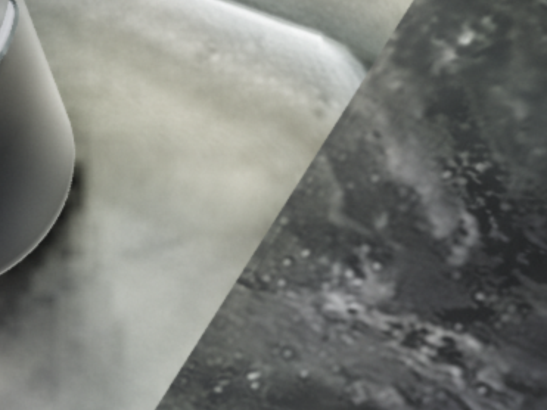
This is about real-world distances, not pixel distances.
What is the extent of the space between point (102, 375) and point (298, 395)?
179mm

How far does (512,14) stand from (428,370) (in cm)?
9.0

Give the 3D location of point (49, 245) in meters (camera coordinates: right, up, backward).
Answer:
(-0.069, -0.012, -0.611)

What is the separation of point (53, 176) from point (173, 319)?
5.6 centimetres

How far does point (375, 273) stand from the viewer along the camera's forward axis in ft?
1.42

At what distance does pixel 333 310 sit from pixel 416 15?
0.251 feet

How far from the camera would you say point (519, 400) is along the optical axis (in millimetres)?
416

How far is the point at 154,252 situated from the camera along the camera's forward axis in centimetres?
60.6

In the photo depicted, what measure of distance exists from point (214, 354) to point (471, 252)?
0.196ft

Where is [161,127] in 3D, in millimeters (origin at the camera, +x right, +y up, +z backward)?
(-35, 24, -623)

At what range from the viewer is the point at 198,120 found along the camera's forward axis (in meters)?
0.62

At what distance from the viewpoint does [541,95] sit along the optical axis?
17.64 inches

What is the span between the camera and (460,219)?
0.44 m

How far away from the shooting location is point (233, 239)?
604mm

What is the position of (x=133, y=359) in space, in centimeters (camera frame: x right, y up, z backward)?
(-4.2, -4.6, -59.2)

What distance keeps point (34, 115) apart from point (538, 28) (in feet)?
0.55

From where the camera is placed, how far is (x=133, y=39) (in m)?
0.64

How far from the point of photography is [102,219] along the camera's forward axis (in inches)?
24.12
